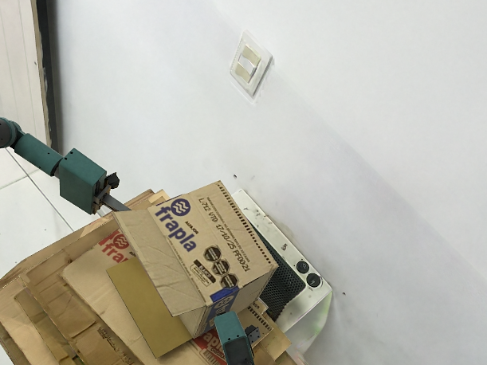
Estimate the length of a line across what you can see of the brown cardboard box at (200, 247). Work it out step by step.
Real size: about 32.8 cm
Endpoints: (119, 294), (248, 221)
Size in the image = sqrt((248 - 119)^2 + (294 - 221)^2) = 148 px
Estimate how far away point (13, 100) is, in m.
1.925
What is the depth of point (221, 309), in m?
1.012
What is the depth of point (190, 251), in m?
0.973
